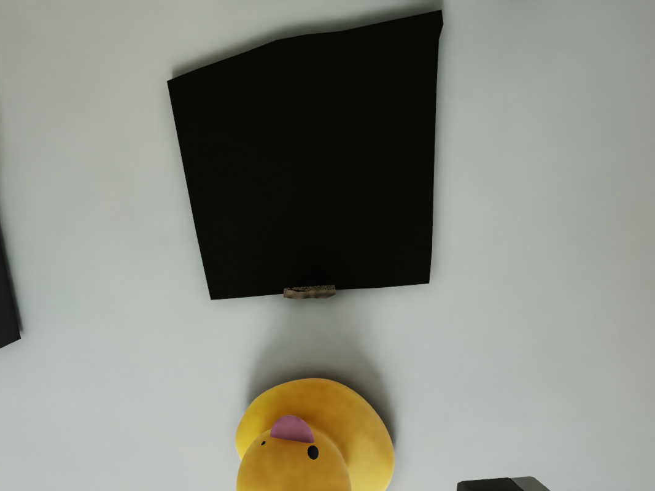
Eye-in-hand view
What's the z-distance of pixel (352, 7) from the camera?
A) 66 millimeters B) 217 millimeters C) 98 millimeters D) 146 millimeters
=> D
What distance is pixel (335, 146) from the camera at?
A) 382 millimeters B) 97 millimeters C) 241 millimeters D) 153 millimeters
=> D
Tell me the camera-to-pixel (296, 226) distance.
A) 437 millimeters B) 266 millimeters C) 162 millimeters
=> C
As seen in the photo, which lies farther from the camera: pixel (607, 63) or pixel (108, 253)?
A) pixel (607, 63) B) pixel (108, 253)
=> B
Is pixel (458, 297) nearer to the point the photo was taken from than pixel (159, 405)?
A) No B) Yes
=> B
